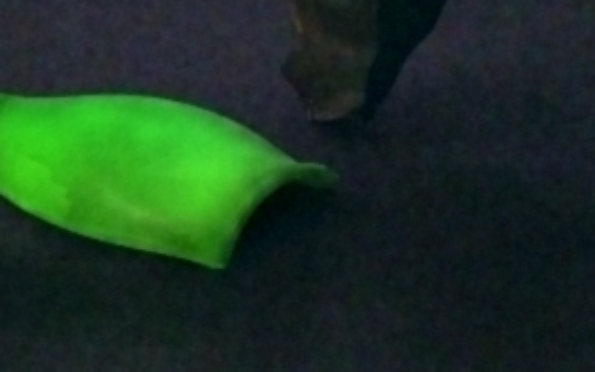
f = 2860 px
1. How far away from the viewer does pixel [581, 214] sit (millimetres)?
382 mm
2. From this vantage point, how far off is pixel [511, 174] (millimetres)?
394 mm
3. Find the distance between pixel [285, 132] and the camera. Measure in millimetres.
412 mm
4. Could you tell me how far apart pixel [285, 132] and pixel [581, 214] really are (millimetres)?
51 mm
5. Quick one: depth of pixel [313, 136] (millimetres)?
410 mm
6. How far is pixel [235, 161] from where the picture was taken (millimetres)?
387 mm
